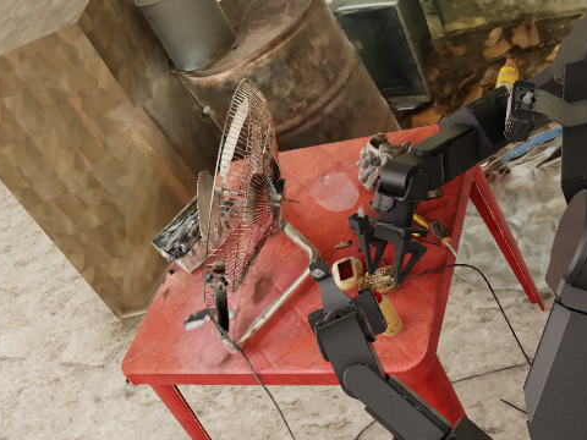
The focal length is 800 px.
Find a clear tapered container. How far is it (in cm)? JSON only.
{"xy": [323, 190], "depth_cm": 182.4}
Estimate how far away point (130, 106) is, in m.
2.348
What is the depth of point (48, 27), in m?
2.281
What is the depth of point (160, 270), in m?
2.815
